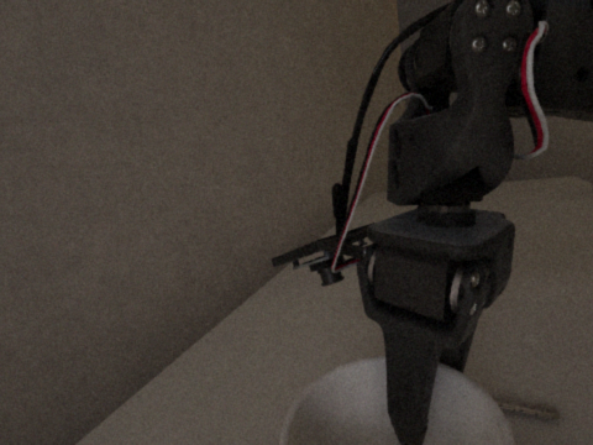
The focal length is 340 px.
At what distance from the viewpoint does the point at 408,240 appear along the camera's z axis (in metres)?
0.12

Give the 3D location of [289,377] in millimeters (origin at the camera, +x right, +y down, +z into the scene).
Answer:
(-5, 137, 305)

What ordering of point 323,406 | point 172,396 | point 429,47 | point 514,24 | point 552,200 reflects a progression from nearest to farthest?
point 514,24 → point 429,47 → point 323,406 → point 172,396 → point 552,200

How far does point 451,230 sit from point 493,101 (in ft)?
0.15

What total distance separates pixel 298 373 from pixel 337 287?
7.00 inches

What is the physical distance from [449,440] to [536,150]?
0.14 metres

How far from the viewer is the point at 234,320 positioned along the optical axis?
432 millimetres

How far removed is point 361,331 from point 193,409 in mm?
167

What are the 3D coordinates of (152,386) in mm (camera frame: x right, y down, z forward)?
(-131, 151, 335)

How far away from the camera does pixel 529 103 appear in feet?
0.27

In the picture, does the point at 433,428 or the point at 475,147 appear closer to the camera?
the point at 475,147

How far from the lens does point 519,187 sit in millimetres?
889

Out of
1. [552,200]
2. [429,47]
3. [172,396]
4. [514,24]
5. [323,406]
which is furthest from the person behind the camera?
[552,200]

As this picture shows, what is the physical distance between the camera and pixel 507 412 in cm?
22.0

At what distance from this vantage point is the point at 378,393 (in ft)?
0.55

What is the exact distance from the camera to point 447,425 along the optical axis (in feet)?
0.51

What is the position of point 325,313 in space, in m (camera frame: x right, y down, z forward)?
(0.036, 0.108, 0.405)

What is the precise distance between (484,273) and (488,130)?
0.05 meters

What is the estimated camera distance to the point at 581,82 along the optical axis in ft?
0.34

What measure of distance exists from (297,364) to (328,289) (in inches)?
6.21

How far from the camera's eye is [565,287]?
35.6 cm

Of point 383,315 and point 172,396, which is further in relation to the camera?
point 172,396

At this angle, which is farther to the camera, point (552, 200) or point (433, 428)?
point (552, 200)
